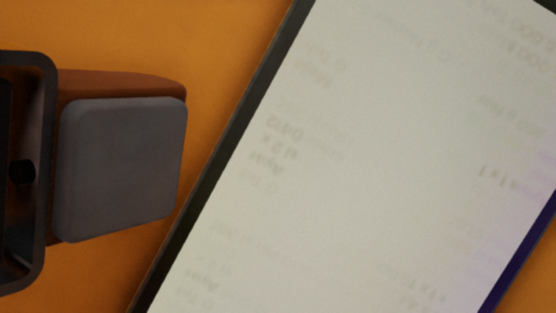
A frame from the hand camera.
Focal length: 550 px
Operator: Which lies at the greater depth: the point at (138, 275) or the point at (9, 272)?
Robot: the point at (138, 275)
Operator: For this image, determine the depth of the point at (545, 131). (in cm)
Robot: 13.0cm
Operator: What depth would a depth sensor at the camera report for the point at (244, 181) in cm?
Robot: 12.8cm
